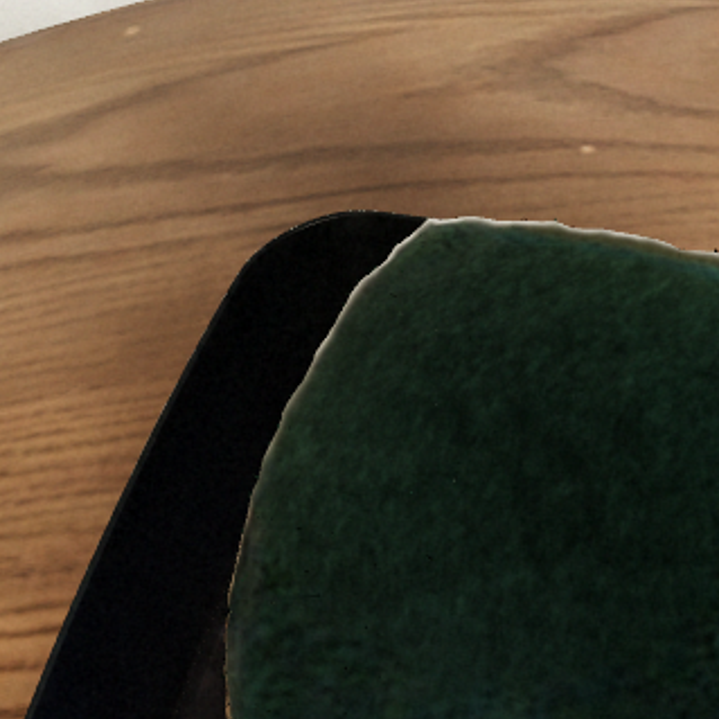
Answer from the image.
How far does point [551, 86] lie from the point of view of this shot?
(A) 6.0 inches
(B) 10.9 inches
B

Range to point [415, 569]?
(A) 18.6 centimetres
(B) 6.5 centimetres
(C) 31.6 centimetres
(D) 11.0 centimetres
B

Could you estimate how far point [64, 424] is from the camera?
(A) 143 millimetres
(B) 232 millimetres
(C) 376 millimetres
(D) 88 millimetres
B

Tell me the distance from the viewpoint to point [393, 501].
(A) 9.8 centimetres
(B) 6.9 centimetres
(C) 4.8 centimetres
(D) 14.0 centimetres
B

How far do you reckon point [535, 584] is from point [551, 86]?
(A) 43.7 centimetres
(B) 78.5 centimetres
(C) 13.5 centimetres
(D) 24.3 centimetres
D

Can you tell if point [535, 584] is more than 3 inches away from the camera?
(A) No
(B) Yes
A

